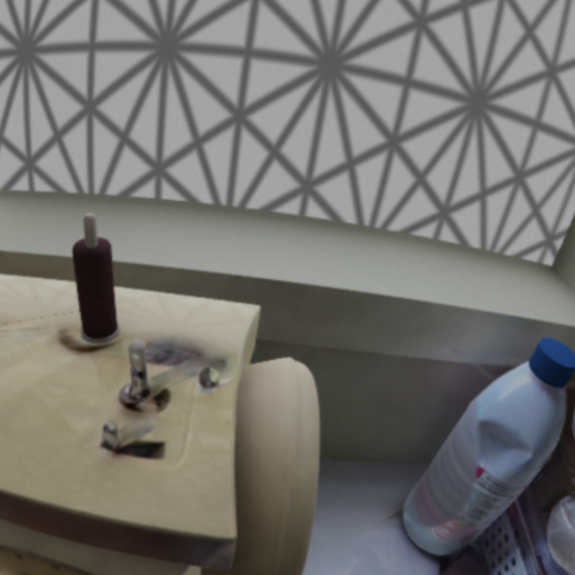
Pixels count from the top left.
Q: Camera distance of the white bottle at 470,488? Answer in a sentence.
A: Relative to the camera, the white bottle at 470,488 sits at a depth of 11.6 inches.
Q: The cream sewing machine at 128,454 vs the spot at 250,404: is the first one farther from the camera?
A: no
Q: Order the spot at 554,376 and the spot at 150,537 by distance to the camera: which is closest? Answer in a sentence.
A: The spot at 554,376 and the spot at 150,537 differ in depth, and the closer of them is the spot at 150,537.
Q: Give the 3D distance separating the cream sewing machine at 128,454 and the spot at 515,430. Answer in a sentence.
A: The cream sewing machine at 128,454 and the spot at 515,430 sit about 10.5 inches from each other.
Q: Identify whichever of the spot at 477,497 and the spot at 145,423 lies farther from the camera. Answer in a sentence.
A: Out of the spot at 477,497 and the spot at 145,423, the one further from the camera is the spot at 477,497.
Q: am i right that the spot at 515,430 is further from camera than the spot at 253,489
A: yes
